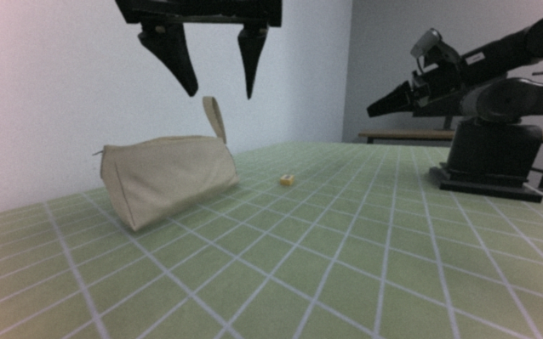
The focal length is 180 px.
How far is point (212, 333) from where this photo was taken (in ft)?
0.372

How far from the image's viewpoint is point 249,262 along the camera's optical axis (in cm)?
17.0

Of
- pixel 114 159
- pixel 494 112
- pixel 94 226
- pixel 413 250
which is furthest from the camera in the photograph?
pixel 494 112

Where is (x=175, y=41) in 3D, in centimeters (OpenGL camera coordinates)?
(-9.8, 13.0, -18.4)

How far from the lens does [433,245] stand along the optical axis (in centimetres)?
18.6

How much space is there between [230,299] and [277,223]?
0.109 meters

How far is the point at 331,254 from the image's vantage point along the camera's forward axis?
0.177m

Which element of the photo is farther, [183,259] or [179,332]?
[183,259]

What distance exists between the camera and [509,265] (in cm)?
15.8

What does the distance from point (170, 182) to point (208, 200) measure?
85mm

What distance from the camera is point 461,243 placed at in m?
0.187

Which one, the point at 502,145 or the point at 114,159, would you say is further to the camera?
the point at 502,145

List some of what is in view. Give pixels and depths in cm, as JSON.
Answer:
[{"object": "beige pencil case", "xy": [128, 174], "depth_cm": 21.0}]

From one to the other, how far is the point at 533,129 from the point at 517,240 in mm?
217

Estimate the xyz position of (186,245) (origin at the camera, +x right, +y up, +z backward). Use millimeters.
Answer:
(-93, -83, -196)

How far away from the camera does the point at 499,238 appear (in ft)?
0.633

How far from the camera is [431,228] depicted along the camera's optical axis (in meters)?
0.212

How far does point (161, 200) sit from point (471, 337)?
0.958 ft
